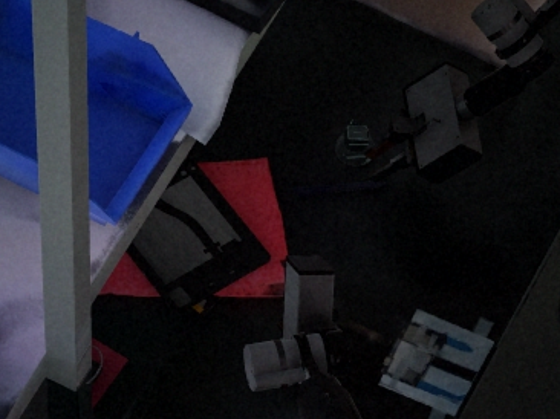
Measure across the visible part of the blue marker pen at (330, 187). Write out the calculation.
Actual size ~ 13.3 cm
Edge pixels: (293, 191), (388, 183)
Size in the image = sqrt((388 - 293)**2 + (191 - 183)**2) = 95 px
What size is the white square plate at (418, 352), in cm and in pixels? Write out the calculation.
Actual size ~ 12.0 cm
Edge pixels: (392, 344), (473, 379)
Size in the image = sqrt((473 - 392)**2 + (379 - 344)**2) = 88 px
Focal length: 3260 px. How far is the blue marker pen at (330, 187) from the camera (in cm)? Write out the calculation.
Depth = focal length * actual size / size in the image = 3260 * 13.3 / 95 = 456.4 cm
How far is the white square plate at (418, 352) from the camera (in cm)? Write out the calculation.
Depth = focal length * actual size / size in the image = 3260 * 12.0 / 88 = 444.5 cm
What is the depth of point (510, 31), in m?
4.30
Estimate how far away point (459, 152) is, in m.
4.37
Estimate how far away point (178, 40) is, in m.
4.08
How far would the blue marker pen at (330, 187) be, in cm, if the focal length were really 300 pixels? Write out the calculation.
Depth = focal length * actual size / size in the image = 300 * 13.3 / 95 = 42.0 cm
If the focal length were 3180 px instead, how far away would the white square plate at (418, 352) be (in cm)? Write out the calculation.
Depth = focal length * actual size / size in the image = 3180 * 12.0 / 88 = 433.6 cm
